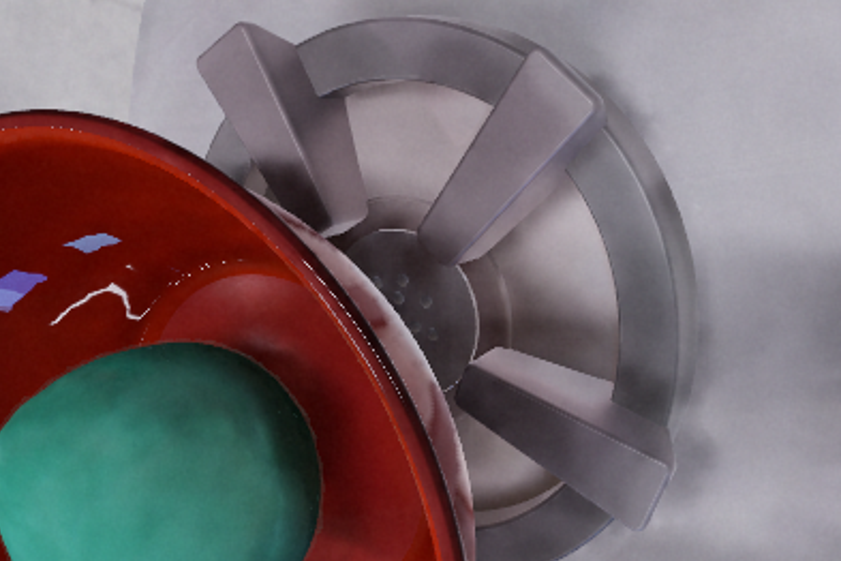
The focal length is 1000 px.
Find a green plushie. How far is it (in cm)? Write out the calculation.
Position in the image: (187, 534)
Opposite edges: (4, 551), (316, 444)
Apparent size = √((316 − 4)² + (551 − 444)²) = 330 px
Actual size ≈ 6.2 cm
Depth = focal length × actual size ÷ apparent size = 1000 × 6.2 ÷ 330 = 18.8 cm
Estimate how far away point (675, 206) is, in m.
0.207
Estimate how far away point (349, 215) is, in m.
0.220
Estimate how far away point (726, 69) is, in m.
0.198
